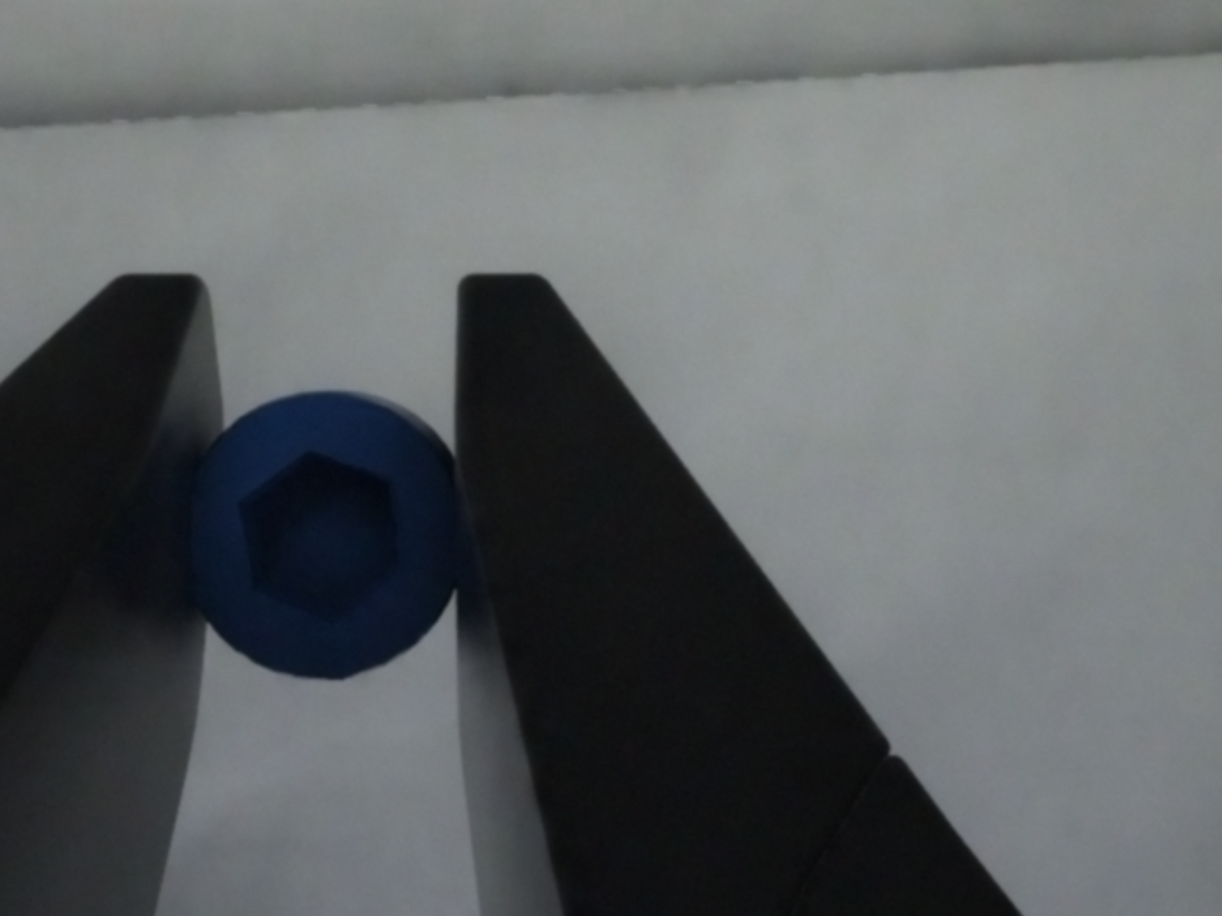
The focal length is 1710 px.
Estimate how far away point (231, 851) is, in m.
0.142
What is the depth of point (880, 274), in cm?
14.6
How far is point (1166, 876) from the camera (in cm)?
14.2
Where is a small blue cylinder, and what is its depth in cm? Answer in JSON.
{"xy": [289, 516], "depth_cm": 8.0}
